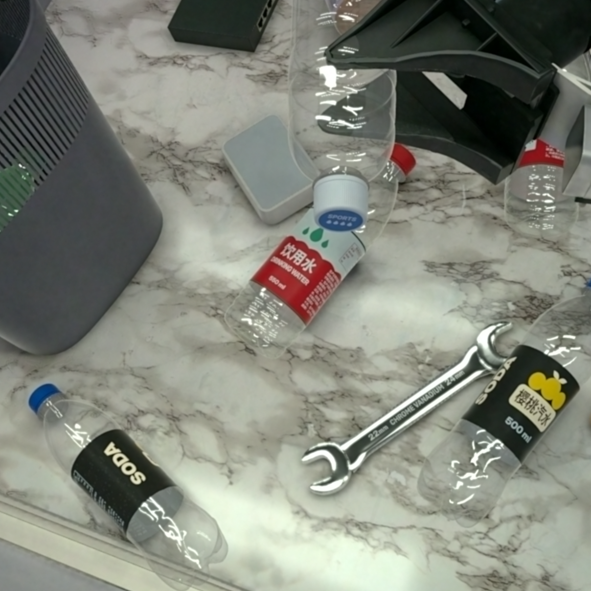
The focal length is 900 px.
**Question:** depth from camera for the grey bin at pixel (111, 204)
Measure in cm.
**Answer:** 81.5 centimeters.

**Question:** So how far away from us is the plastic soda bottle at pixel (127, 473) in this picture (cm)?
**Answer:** 74.8 centimeters.

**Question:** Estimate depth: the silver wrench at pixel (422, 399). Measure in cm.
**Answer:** 76.4 centimeters.

